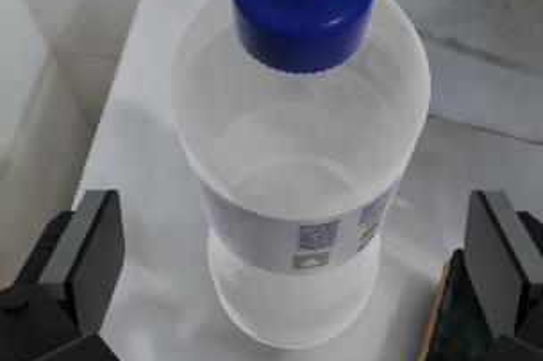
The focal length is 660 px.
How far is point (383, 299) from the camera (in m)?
0.274
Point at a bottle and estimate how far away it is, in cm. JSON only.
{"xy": [267, 154], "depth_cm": 12.8}
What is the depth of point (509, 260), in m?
0.133
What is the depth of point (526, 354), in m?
0.101
